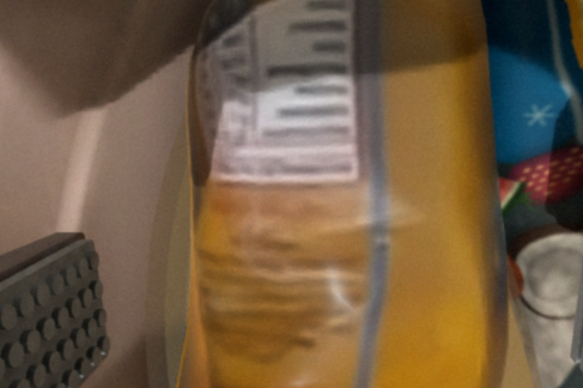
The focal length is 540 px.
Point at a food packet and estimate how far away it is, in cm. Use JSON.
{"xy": [382, 290], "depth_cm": 12.7}
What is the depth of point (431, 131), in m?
0.121
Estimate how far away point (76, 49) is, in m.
0.119
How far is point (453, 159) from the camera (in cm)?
12.4
